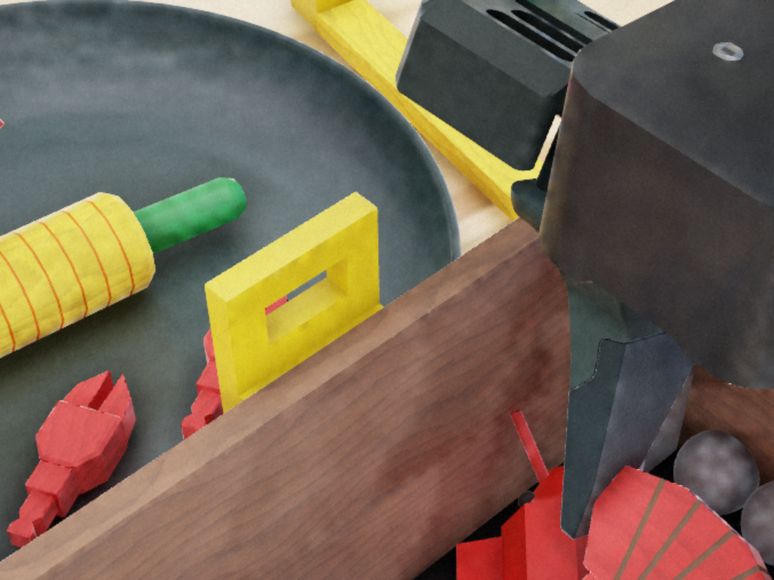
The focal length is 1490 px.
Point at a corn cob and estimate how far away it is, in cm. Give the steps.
Position in the image: (12, 303)
Opposite edges: (12, 231), (59, 329)
Size in the image = √((59 - 12)² + (329 - 231)²) = 109 px
Actual size ≈ 3.2 cm
Depth = focal length · actual size / size in the image = 1490 · 3.2 / 109 = 43.7 cm
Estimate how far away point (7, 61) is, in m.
0.519
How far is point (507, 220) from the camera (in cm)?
50.1
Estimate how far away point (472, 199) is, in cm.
50.7
